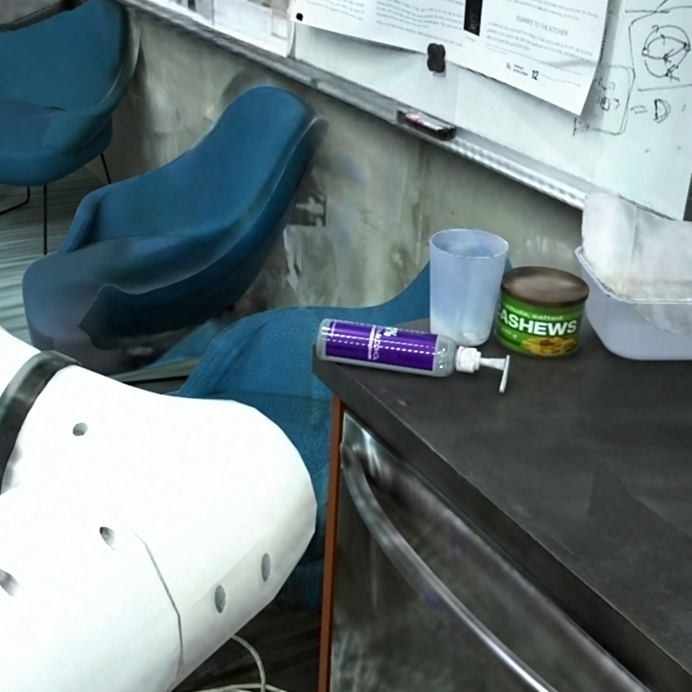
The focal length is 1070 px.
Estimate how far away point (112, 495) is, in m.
0.435
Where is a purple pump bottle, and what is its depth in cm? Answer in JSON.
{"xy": [439, 349], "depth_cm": 116.4}
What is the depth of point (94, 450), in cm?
45.6
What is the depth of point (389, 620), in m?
1.189
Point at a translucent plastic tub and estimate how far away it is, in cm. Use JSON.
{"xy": [638, 331], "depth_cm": 120.1}
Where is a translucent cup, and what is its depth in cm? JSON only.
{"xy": [468, 314], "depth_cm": 123.1}
